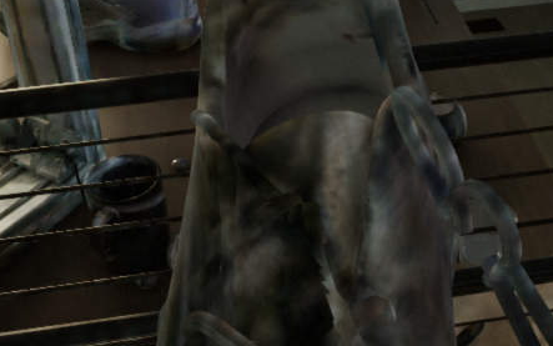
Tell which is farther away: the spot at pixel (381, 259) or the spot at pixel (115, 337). spot at pixel (115, 337)
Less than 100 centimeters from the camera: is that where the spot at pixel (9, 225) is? yes
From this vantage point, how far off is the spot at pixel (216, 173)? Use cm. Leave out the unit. 17.4
